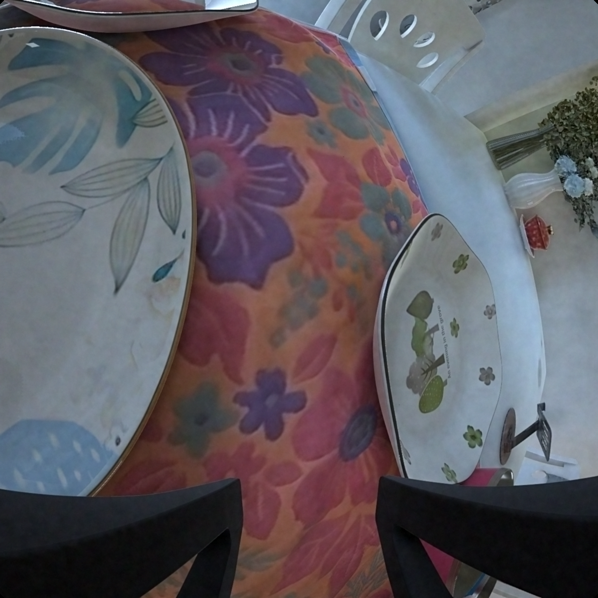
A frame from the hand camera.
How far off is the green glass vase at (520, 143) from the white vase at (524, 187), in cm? That's roughly 12.2cm.
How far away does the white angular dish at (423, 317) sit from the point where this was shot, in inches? Close to 8.0in.
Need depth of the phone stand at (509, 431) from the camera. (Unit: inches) It's 13.9in away.
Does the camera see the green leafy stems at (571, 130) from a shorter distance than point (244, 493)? No
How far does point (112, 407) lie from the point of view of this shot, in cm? Approximately 7.3cm.
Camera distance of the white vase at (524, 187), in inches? Somewhere near 21.3in.
